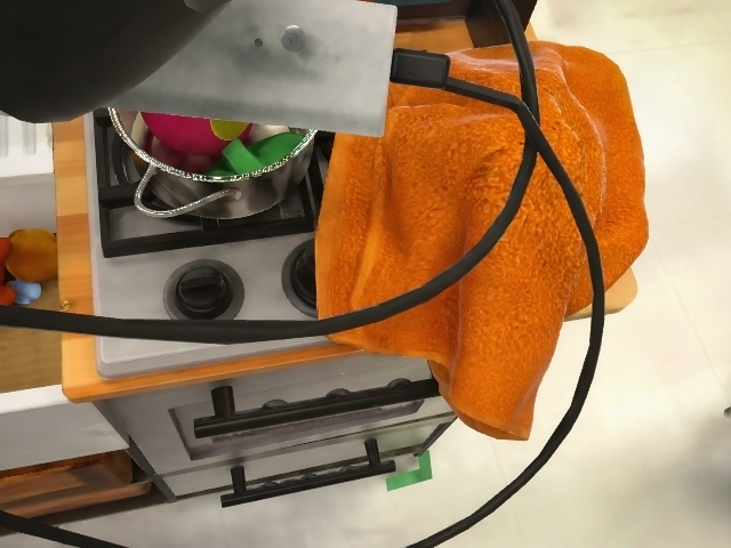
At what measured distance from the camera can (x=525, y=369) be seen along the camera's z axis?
0.38 metres

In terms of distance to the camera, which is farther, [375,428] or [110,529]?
[110,529]

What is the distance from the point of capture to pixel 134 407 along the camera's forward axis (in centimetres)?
49.9

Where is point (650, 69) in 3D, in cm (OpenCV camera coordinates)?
(57.9, -41.6, 141.1)

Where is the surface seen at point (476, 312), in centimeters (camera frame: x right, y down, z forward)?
(6.0, 2.1, 37.5)

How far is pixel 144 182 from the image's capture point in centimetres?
38.7

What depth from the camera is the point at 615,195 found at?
0.45 m

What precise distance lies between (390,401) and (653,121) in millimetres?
1075

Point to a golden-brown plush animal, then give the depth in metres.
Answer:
(30,259), 0.519 metres

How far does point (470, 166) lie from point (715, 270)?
3.312 ft

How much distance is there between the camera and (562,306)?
391 millimetres

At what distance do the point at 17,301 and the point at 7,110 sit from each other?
1.557 feet

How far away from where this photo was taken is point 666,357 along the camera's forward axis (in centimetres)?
112.7

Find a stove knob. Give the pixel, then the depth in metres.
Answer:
(210, 287), 0.425 metres

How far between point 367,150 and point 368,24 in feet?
0.69

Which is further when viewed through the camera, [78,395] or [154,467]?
[154,467]

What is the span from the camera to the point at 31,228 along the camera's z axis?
53.0cm

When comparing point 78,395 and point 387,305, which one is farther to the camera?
point 78,395

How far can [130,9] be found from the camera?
0.10 meters
